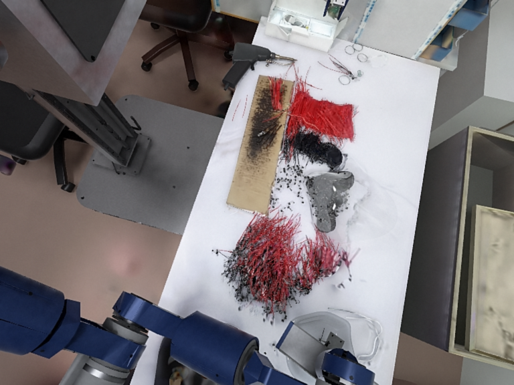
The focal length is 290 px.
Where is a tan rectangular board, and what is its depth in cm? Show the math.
Position in the image: (265, 162)
Edge pixels: (242, 141), (281, 149)
Apparent size = sqrt((281 - 242)^2 + (149 - 141)^2) = 40 px
True size: about 11.2 cm
Depth = focal length * true size / apparent size = 290 * 11.2 / 40 = 81.2 cm
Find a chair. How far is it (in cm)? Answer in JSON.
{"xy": [194, 15], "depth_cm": 124.1}
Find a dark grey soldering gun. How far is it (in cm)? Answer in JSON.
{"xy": [238, 70], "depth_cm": 83.7}
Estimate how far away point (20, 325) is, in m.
0.269
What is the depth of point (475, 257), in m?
0.854
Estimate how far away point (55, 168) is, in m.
1.400
